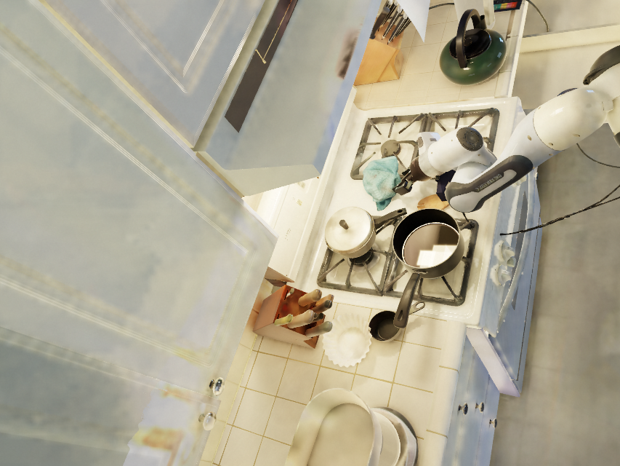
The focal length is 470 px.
How far back from the lens is the black saucepan at (420, 231)?
Roughly 5 feet.
Camera-to-dark green kettle at (455, 68) range?
Roughly 5 feet.
What's the distance to the grate at (329, 285) from the camera position?
Roughly 5 feet.
How much farther into the scene does the light blue panel at (520, 379) lie than the teal cloth at (381, 183)?
Roughly 1 foot.
I need to know if the small black container at (381, 325) is closer than 2 feet to the camera.
No.
I need to know if the spot at pixel (317, 102) is closer than 6 feet to the camera.
Yes.
